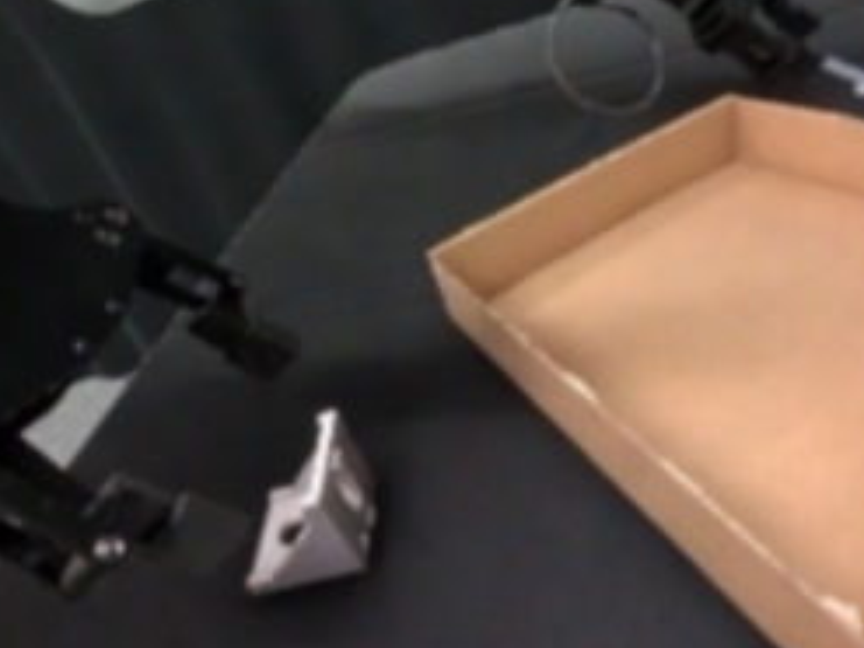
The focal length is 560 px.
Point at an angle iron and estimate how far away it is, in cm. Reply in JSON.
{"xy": [341, 509], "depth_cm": 17.5}
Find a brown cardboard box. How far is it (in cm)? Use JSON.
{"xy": [823, 285], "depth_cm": 23.3}
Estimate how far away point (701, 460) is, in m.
0.18
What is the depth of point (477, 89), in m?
0.59
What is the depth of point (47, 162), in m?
1.23
